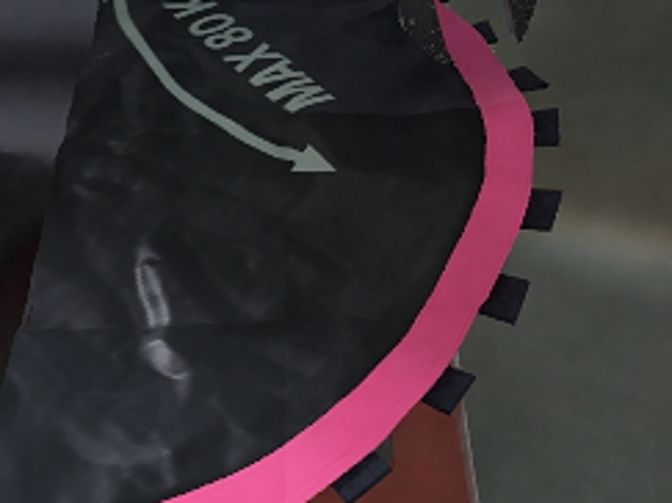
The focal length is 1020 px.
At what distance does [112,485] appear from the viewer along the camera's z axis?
0.637 meters

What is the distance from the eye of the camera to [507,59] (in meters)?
1.687

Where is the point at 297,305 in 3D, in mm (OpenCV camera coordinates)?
(-27, 37, 732)

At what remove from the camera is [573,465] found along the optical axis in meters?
1.180

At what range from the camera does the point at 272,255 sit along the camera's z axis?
0.749m

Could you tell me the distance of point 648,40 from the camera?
66.58 inches

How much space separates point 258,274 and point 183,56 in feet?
0.829

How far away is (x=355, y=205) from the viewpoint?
2.512 feet

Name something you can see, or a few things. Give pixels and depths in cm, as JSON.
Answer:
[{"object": "black mat", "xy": [186, 377], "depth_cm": 69.4}]

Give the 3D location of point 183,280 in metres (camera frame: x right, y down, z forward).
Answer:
(-0.108, 0.019, 0.741)

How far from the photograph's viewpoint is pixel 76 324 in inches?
28.59

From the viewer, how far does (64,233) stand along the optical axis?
2.540 ft
